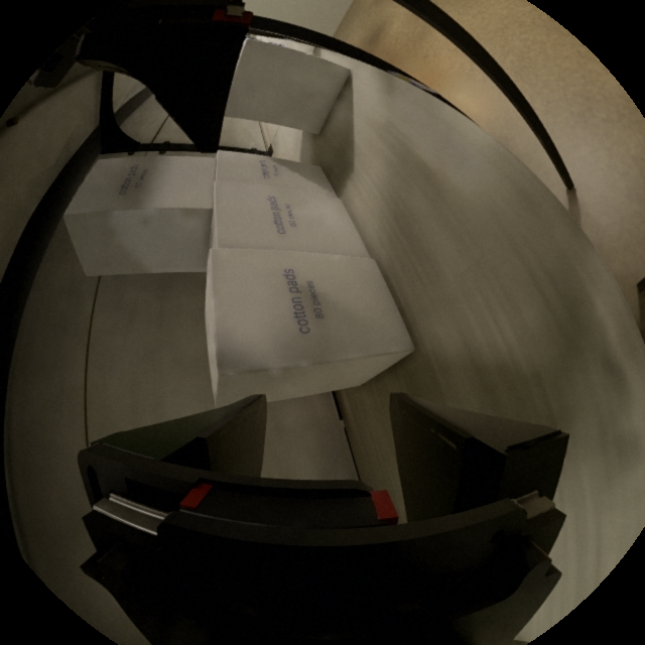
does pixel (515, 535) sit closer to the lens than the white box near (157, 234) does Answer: Yes
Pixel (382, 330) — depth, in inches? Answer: 7.7 inches
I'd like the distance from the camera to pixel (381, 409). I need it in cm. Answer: 24.1 centimeters
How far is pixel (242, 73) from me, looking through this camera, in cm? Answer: 20.7 centimeters
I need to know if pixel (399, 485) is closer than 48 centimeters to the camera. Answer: Yes
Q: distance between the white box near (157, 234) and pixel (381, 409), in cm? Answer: 27.3 centimeters
